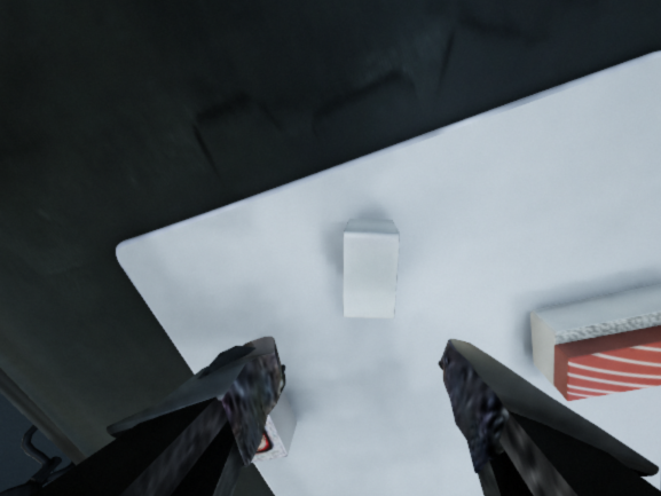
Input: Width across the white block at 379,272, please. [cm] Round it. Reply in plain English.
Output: The white block at 379,272 has a width of 2 centimetres.
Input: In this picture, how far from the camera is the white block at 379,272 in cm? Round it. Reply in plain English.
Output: In camera coordinates, the white block at 379,272 has a depth of 10 centimetres.
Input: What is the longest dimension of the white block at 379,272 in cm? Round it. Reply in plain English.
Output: Lengthwise, the white block at 379,272 comes in at around 4 centimetres.
